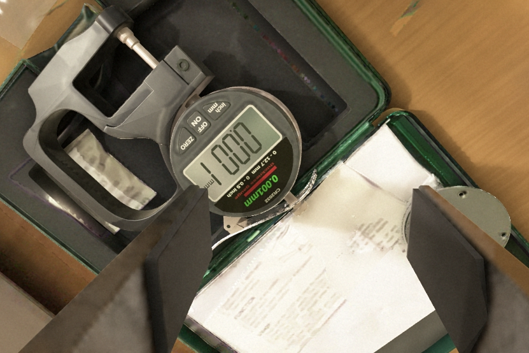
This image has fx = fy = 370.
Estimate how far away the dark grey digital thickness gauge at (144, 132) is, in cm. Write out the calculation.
Physical size: about 12.2 cm
Opposite edges: (40, 72), (283, 212)
Size in the image = sqrt((283 - 40)^2 + (212 - 72)^2) = 280 px
Distance = focal length * physical size / size in the image = 370 * 12.2 / 280 = 16.1 cm
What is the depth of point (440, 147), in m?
0.18
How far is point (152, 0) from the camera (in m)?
0.17
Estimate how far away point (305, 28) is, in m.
0.17
